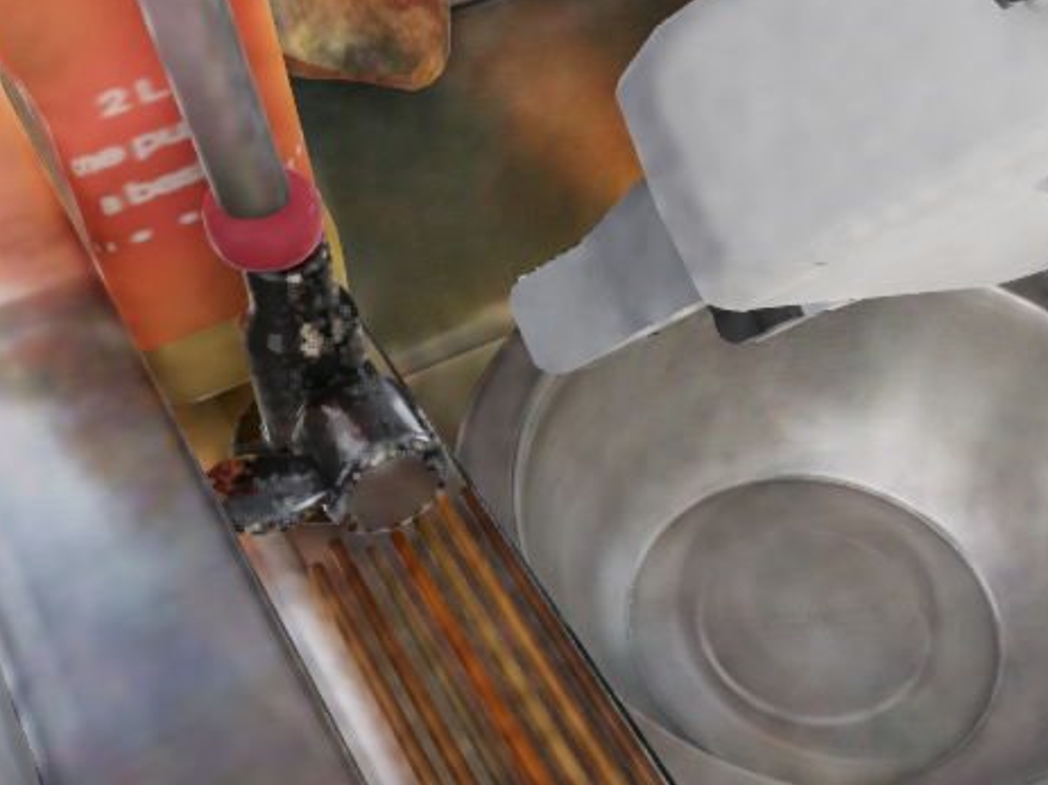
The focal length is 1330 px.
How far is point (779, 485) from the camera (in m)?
0.630
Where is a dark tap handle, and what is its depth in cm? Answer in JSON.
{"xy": [356, 440], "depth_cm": 34.8}
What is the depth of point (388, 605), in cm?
37.6
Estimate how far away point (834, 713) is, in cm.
55.6
